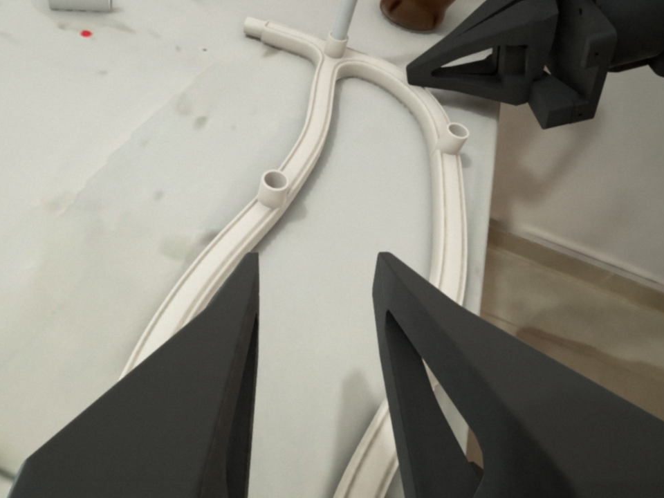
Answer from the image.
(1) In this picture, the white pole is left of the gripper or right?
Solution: right
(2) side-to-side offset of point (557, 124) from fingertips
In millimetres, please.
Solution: right: 168
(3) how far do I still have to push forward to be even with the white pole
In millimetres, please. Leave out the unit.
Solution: 244
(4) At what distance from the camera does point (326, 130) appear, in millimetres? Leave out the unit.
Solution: 288
